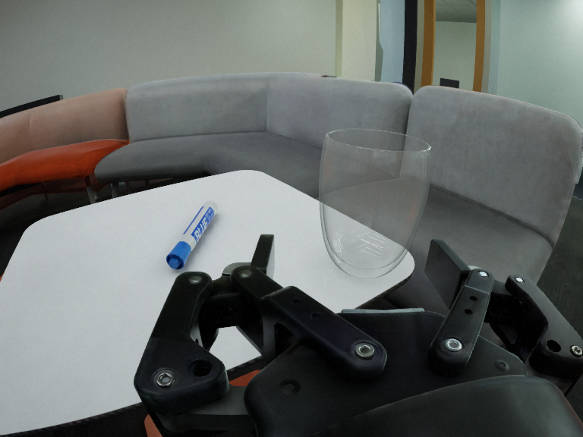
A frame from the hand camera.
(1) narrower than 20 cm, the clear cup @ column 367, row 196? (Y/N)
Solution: Y
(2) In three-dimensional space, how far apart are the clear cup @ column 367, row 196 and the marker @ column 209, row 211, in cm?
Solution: 19.9
